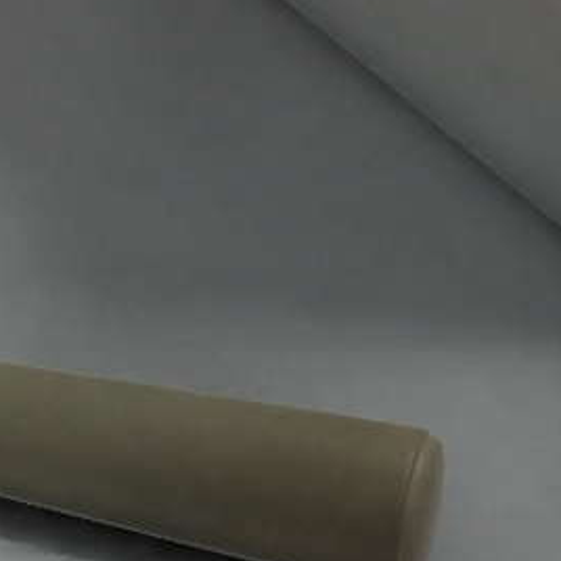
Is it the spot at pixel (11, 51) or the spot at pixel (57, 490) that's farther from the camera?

In this photo, of the spot at pixel (11, 51) and the spot at pixel (57, 490), the more distant one is the spot at pixel (11, 51).

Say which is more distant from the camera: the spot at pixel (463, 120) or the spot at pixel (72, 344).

Of the spot at pixel (463, 120) and the spot at pixel (72, 344), the camera is farther from the spot at pixel (463, 120).

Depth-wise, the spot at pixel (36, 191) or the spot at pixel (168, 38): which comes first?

Of the two, the spot at pixel (36, 191) and the spot at pixel (168, 38), the one nearest the camera is the spot at pixel (36, 191).

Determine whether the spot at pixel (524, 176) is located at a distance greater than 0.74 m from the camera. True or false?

false

